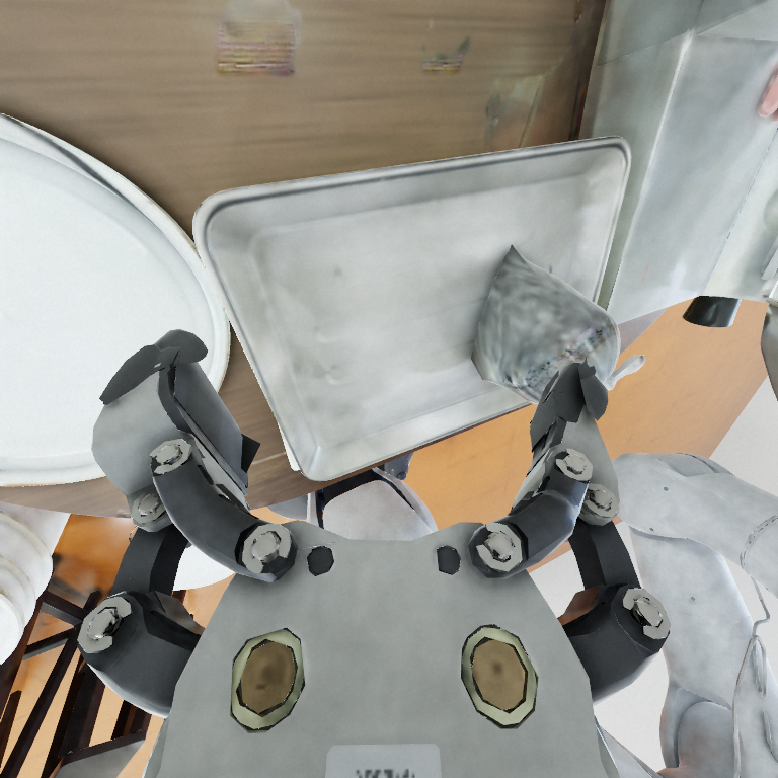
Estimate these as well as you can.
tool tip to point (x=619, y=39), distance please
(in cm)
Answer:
My estimate: 38.3 cm.
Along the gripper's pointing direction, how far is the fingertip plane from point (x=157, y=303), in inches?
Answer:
Around 5.7 in forward.
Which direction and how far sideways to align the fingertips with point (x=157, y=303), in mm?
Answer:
Maybe 203 mm to the left.
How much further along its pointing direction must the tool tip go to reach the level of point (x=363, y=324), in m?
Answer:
Roughly 0.105 m.
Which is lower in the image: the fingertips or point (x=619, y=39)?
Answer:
The fingertips are lower in the image.
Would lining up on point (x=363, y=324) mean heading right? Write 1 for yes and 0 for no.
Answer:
0
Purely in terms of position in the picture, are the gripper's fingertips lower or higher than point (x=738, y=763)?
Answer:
The gripper's fingertips are higher in the picture.
